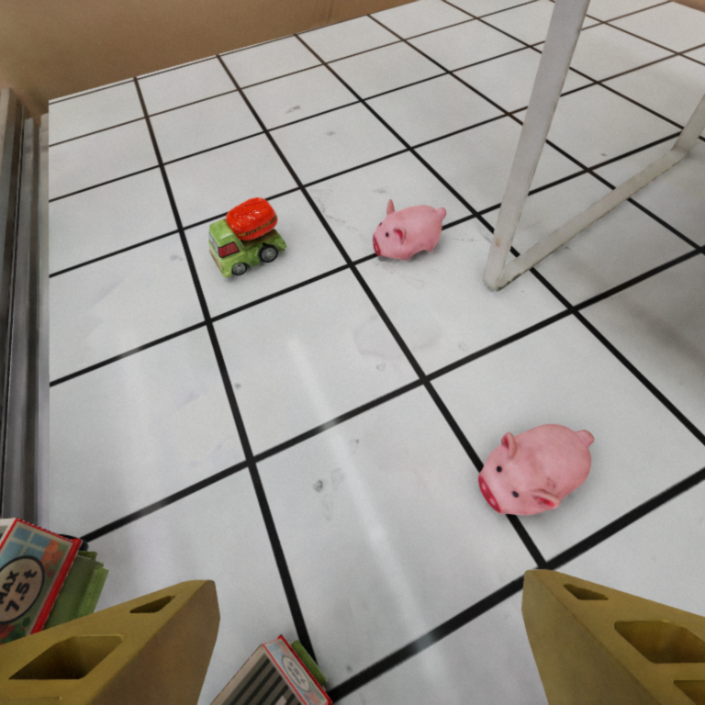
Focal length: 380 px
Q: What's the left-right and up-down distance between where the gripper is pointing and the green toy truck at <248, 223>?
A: Left: 76 mm and up: 93 mm.
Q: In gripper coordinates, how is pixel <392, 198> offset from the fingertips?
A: Right: 17 mm, up: 115 mm and forward: 244 mm.
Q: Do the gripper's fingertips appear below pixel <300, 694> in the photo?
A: No.
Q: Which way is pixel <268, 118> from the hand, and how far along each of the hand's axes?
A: Left: 100 mm, up: 202 mm and forward: 348 mm.
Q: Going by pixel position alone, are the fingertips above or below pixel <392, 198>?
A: Below.
